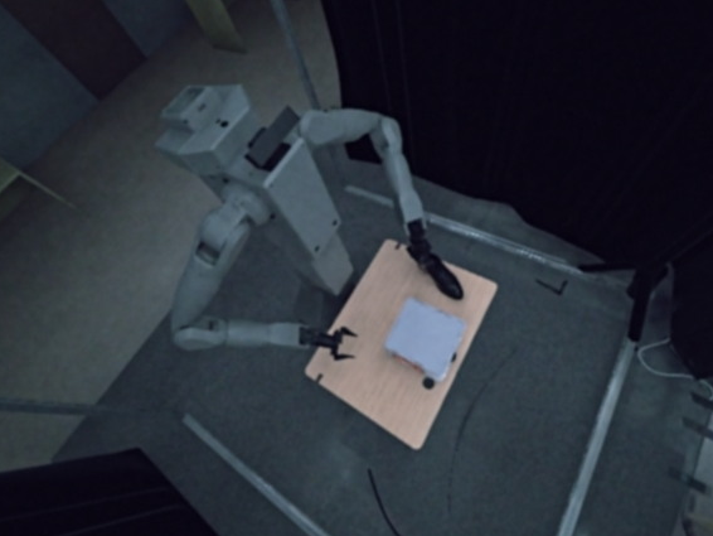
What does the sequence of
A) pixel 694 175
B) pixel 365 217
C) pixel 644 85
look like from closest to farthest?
pixel 644 85
pixel 694 175
pixel 365 217

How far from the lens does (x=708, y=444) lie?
5.597 ft

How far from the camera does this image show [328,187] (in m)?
2.962

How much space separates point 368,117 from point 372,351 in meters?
0.994

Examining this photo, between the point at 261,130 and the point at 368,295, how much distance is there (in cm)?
100.5

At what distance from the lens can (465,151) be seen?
7.125 ft

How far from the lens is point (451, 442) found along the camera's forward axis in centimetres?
193.1

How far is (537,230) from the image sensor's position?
2.375m

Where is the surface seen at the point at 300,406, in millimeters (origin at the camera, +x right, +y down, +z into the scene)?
(-373, 904, 2189)

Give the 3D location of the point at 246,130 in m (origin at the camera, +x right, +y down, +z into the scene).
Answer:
(-0.311, -0.385, 0.915)

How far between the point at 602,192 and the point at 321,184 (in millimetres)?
1620

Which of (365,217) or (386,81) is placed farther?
(365,217)

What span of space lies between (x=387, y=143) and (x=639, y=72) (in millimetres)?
964

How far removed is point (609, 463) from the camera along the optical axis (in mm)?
1750

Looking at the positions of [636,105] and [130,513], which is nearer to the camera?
[636,105]

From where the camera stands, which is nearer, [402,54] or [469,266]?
[402,54]

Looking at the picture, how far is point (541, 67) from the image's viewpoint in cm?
151.7

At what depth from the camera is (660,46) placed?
3.762 feet

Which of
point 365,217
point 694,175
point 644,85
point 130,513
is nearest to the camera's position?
point 644,85

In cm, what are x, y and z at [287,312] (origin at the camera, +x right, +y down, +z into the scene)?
(-52.5, 32.9, 250.7)

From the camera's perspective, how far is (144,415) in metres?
1.963

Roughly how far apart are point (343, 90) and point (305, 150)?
1.680 m

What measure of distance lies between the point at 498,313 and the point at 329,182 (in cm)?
177.6
